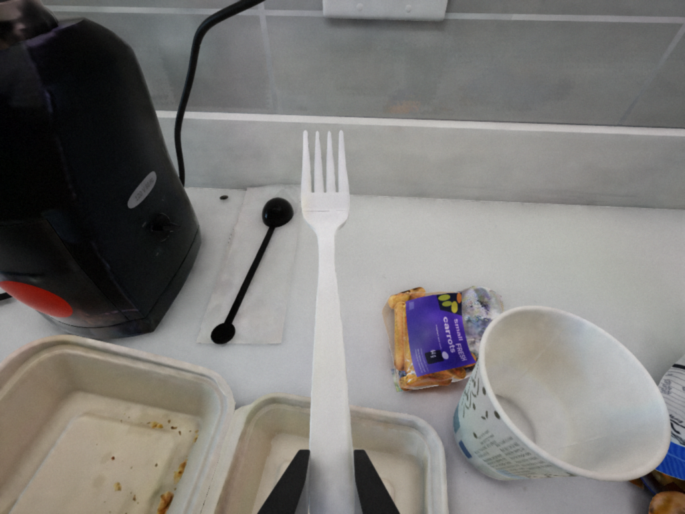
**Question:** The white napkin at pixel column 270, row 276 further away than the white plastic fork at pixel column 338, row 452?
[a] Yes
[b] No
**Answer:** a

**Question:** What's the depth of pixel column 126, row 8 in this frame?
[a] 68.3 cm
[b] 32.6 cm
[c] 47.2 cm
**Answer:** b

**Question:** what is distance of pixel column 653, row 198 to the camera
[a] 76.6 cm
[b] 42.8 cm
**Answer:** b

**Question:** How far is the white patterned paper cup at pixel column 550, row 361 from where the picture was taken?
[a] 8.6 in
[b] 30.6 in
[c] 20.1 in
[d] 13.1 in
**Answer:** a

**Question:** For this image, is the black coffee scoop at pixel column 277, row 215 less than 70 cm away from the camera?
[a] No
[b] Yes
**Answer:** b

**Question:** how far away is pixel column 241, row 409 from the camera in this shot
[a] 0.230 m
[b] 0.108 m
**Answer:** a

